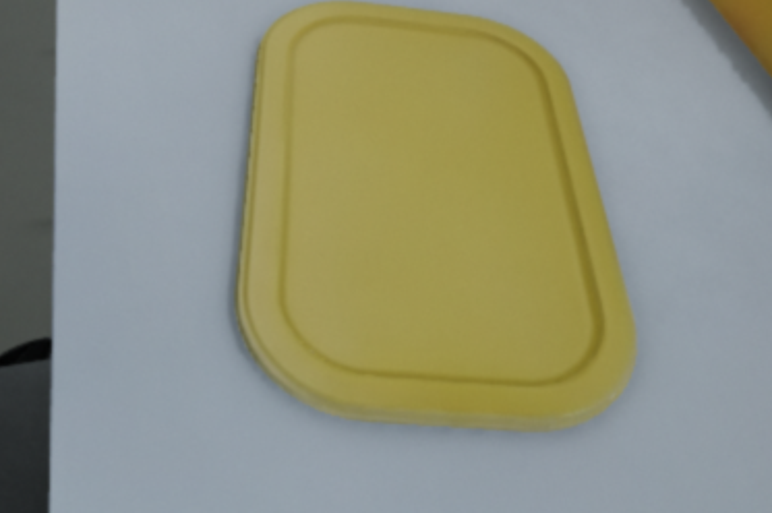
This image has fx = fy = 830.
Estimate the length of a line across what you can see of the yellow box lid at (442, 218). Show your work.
Real size ≈ 16.5 cm
Endpoints: (242, 200), (612, 234)
Size in pixels = √((612 - 242)² + (234 - 200)²) = 372 px
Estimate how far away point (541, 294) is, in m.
0.347
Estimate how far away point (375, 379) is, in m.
0.307
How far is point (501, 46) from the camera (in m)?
0.451
